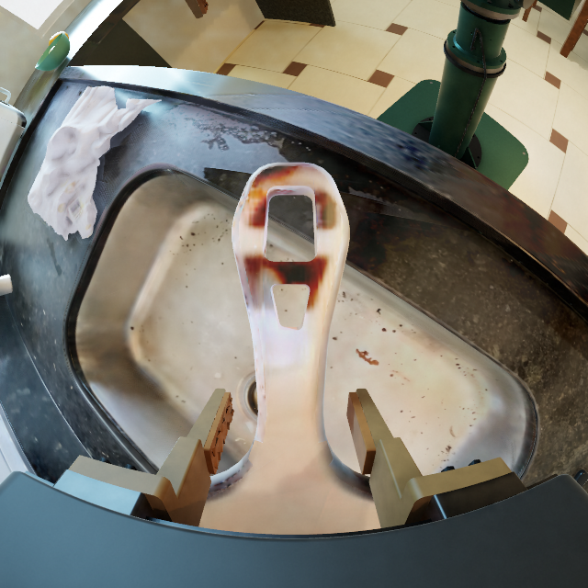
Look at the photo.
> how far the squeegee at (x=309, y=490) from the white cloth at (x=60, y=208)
17.4 in
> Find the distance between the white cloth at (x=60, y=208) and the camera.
12.0 in
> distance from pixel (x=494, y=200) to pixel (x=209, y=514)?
10.6 in
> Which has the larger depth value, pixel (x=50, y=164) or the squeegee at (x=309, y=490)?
pixel (x=50, y=164)
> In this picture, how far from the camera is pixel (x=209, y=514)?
4.0 in
